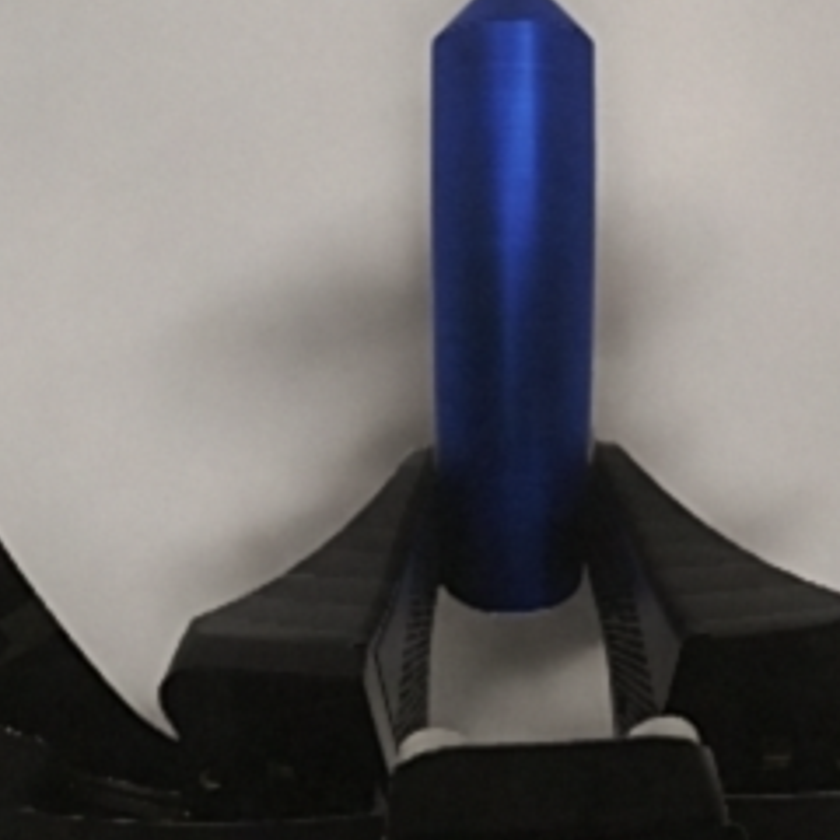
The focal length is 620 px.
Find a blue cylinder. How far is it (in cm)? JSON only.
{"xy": [491, 362], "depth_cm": 9.4}
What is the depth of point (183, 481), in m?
0.14
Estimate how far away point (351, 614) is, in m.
0.06
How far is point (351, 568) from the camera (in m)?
0.08
